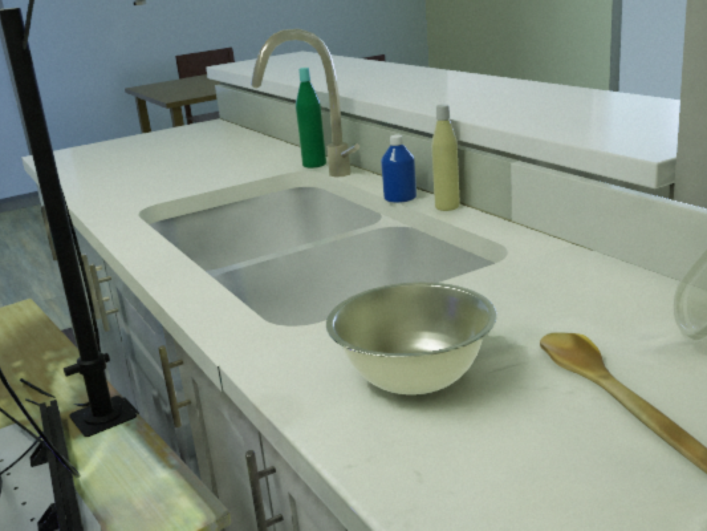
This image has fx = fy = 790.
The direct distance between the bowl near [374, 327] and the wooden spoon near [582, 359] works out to 26cm.
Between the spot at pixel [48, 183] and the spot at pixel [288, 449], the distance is 50cm.
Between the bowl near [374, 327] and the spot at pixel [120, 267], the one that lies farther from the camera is the spot at pixel [120, 267].
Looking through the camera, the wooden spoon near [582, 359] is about 94cm away.
